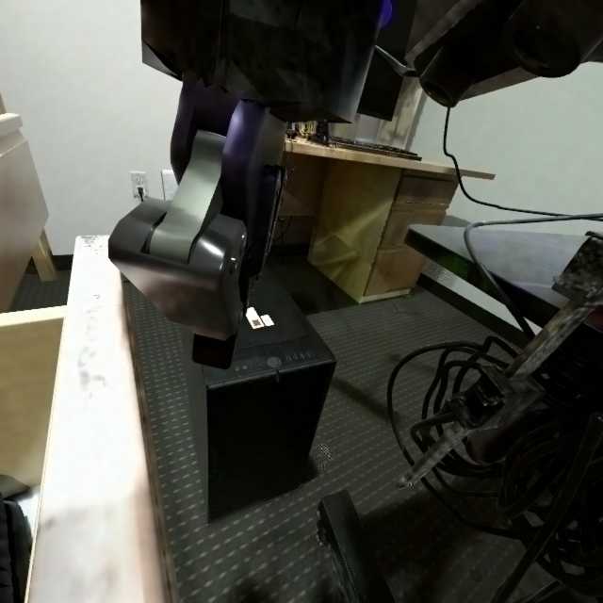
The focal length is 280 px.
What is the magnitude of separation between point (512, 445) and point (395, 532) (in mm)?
650

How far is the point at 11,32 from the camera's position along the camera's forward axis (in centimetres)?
98.1

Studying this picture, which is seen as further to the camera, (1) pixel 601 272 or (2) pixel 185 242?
(1) pixel 601 272

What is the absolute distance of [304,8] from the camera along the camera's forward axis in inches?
2.62

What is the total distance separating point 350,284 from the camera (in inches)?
66.36

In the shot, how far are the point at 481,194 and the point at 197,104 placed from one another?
192.8cm

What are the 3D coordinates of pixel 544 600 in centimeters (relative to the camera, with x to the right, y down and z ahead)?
(21.7, 26.8, 25.1)

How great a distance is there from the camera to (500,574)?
66.3cm

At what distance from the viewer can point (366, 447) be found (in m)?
0.884

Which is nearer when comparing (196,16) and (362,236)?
(196,16)

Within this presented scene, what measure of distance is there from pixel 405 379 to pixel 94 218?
1639 millimetres

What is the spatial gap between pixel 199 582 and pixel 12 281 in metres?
0.657

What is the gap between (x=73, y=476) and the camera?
0.198 ft

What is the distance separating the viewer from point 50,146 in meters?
1.174

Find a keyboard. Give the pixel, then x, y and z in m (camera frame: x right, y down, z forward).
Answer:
(391, 153), at (0.333, -0.548, 1.037)

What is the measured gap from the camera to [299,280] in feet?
5.850

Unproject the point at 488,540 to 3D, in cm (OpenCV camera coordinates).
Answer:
(47.9, 61.2, 71.9)

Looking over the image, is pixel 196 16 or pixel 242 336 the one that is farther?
pixel 242 336
